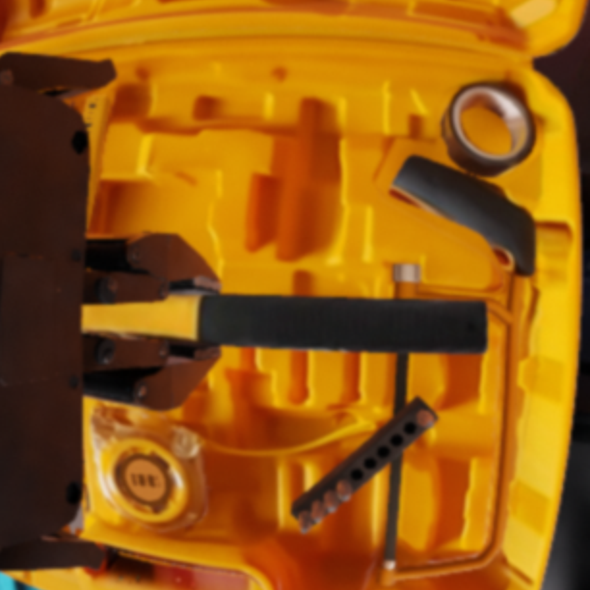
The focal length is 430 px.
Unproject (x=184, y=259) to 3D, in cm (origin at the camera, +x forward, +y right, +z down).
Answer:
(13.6, -3.6, -1.1)

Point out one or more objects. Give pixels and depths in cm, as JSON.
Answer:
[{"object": "black handle", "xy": [469, 205], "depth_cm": 18.4}, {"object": "bit holder", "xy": [417, 425], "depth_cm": 17.3}, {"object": "tape measure", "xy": [139, 452], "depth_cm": 18.1}]

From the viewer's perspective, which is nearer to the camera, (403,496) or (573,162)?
(573,162)

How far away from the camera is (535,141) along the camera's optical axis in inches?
6.65

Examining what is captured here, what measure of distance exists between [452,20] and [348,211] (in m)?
0.110

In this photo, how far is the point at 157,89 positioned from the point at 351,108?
4.18 inches

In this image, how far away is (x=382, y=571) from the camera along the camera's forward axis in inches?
7.25

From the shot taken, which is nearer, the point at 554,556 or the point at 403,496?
the point at 403,496

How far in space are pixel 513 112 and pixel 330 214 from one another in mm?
104

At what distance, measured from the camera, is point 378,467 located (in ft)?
0.570

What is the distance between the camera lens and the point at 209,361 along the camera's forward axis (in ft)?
0.525

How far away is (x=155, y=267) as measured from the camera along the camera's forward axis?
0.120 m

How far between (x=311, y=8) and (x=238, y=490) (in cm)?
23.2

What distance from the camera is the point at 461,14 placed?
16.6cm

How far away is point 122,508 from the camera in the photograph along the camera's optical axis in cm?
18.1

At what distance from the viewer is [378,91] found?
19.3 centimetres

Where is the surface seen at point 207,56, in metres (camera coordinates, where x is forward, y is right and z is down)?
(0.178, -0.046, -0.111)

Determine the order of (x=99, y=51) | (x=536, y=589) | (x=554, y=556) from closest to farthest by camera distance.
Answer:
(x=536, y=589)
(x=99, y=51)
(x=554, y=556)
